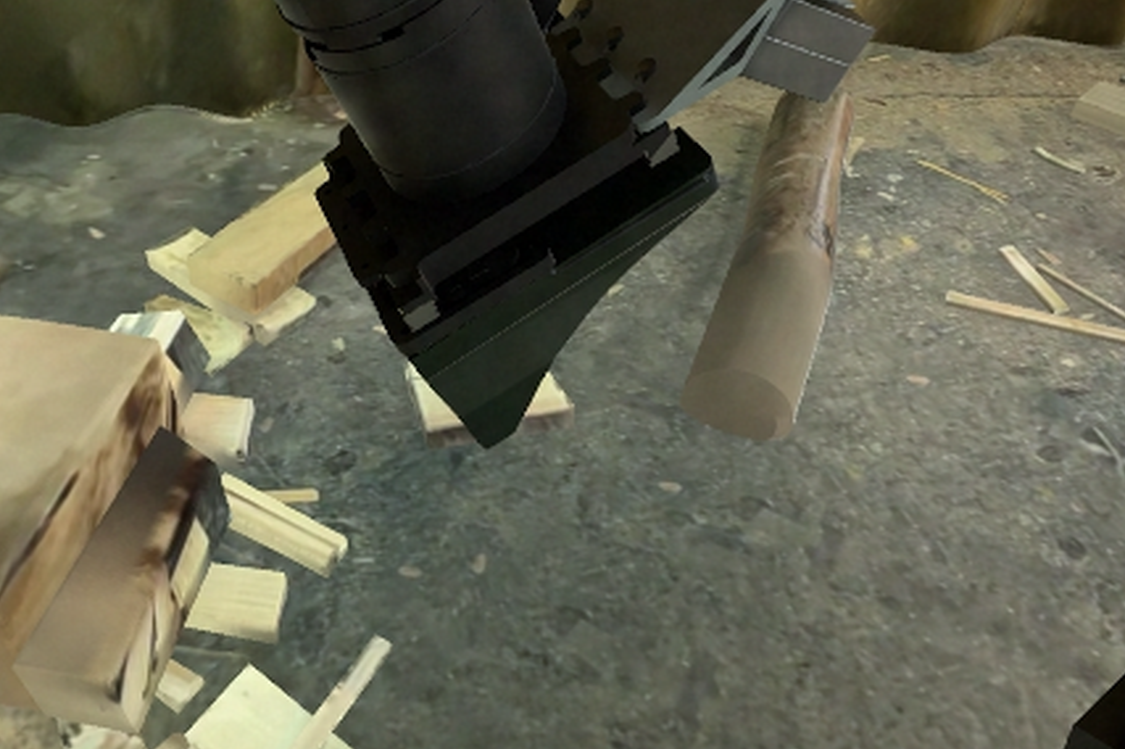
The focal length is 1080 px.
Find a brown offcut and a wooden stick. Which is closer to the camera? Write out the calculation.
Brown offcut: at (127, 623), depth ≈ 29.6 cm
Wooden stick: at (775, 309), depth ≈ 38.2 cm
Depths: 29.6 < 38.2
Closer to the camera: brown offcut
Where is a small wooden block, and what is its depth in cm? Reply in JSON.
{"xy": [1092, 106], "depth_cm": 49.9}
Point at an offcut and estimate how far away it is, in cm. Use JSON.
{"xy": [283, 531], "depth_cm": 35.7}
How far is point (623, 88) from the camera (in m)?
0.296
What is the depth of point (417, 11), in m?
0.251
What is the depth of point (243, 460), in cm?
38.0
